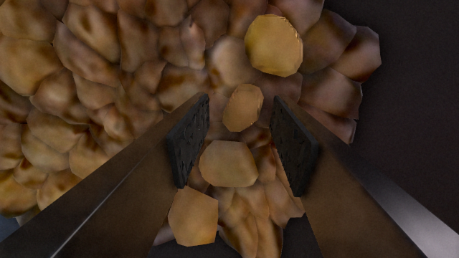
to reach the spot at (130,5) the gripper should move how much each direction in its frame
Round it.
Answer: 7 cm left; 6 cm up; 2 cm forward.
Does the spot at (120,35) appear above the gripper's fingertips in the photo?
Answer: Yes.
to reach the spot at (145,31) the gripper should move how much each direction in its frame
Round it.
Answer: 6 cm left; 4 cm up; 2 cm forward.
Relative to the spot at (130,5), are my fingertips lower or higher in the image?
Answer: Lower.
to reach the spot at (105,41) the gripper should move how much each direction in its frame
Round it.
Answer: 9 cm left; 4 cm up; 2 cm forward.
